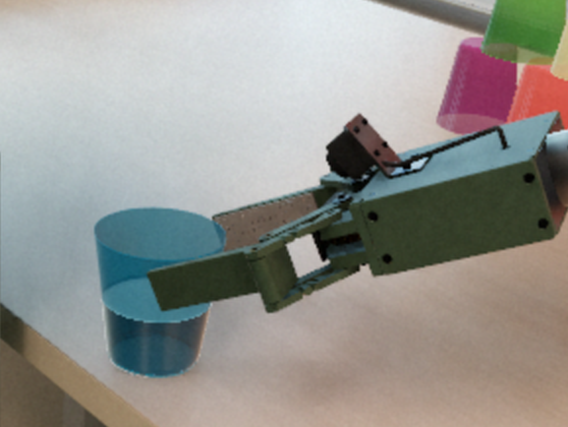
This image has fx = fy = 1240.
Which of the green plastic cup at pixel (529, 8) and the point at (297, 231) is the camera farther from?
The green plastic cup at pixel (529, 8).

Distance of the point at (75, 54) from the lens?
About 137.1 cm.

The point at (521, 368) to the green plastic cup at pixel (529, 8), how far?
About 46.4 cm.

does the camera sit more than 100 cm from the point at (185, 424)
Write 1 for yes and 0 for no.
0

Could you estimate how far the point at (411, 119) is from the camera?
About 125.5 cm.

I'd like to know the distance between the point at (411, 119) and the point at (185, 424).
About 63.7 cm.

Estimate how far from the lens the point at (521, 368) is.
About 78.2 cm.

